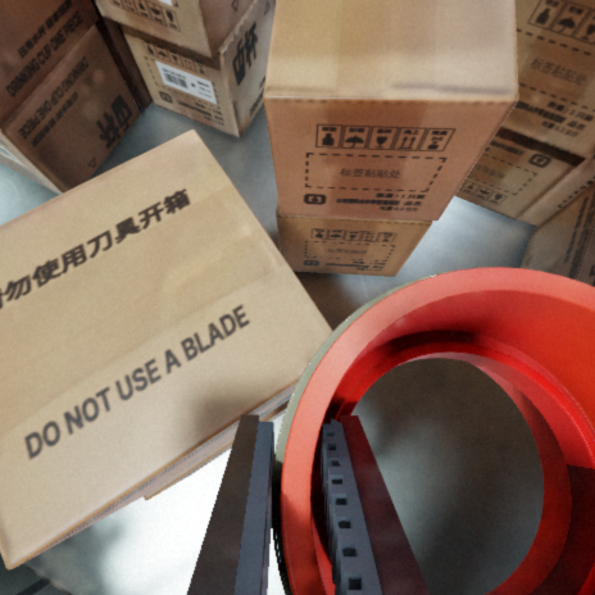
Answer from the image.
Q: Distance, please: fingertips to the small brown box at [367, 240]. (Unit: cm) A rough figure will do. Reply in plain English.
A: Close to 28 centimetres.
